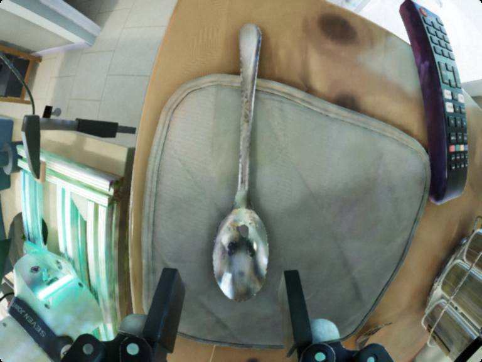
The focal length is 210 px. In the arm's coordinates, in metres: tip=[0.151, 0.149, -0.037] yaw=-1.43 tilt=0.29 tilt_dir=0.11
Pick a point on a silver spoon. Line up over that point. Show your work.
Silver spoon: at (242, 273)
Spot straight below the gripper: (232, 251)
Offset right in the image ~ 0.006 m
Offset up in the image ~ -0.013 m
Image right, in the arm's axes = (cos(yaw), sin(yaw)) = (cos(-1.43), sin(-1.43)) = (0.140, -0.990)
Image up, in the arm's axes = (-sin(yaw), cos(yaw)) = (0.990, 0.140)
Move = offset right * image right + offset up * image up = 0.006 * (0.140, -0.990) + (-0.013) * (0.990, 0.140) = (-0.012, -0.008) m
Target = tip + move = (0.151, 0.149) + (-0.012, -0.008) = (0.139, 0.141) m
Distance to move = sqrt((-0.012)**2 + (-0.008)**2) = 0.014 m
Already lined up (within 0.02 m)? 0.014 < 0.02, so yes
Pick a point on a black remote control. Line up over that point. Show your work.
Black remote control: at (444, 163)
Spot straight below the gripper: (232, 251)
Offset right in the image ~ 0.161 m
Offset up in the image ~ 0.060 m
Image right, in the arm's axes = (cos(yaw), sin(yaw)) = (cos(-1.43), sin(-1.43)) = (0.140, -0.990)
Image up, in the arm's axes = (-sin(yaw), cos(yaw)) = (0.990, 0.140)
Move = offset right * image right + offset up * image up = 0.161 * (0.140, -0.990) + 0.060 * (0.990, 0.140) = (0.082, -0.151) m
Target = tip + move = (0.151, 0.149) + (0.082, -0.151) = (0.233, -0.002) m
Distance to move = sqrt(0.082**2 + (-0.151)**2) = 0.172 m
Already lined up (within 0.02 m)? 0.172 >= 0.02, so no
